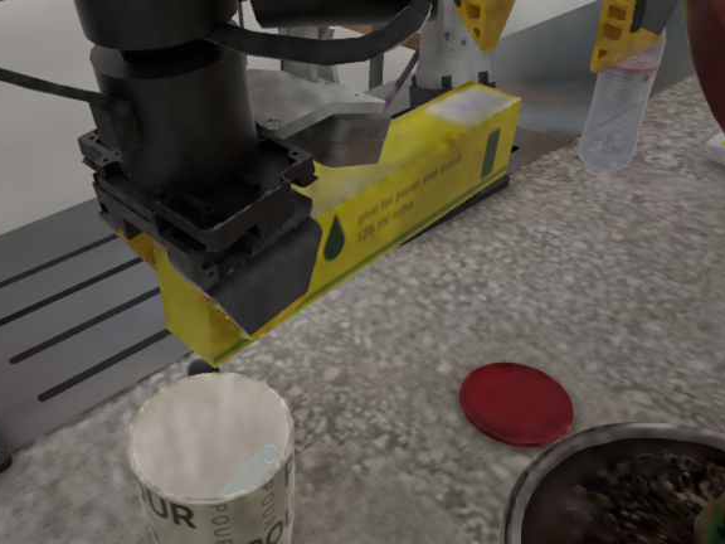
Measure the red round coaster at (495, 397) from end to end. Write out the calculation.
Actual size ≈ 8.8 cm
Edge pixels: (459, 404), (572, 404)
Apparent size = 572 − 459 = 113 px
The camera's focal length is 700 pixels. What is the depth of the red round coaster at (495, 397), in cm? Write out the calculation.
Distance from the camera = focal length × actual size ÷ apparent size = 700 × 8.8 ÷ 113 = 54.5 cm
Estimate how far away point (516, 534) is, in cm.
29.7
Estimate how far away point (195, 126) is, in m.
0.254
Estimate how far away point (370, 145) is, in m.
0.331
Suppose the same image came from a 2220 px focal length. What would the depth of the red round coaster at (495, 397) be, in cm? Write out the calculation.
Distance from the camera = focal length × actual size ÷ apparent size = 2220 × 8.8 ÷ 113 = 172.9 cm
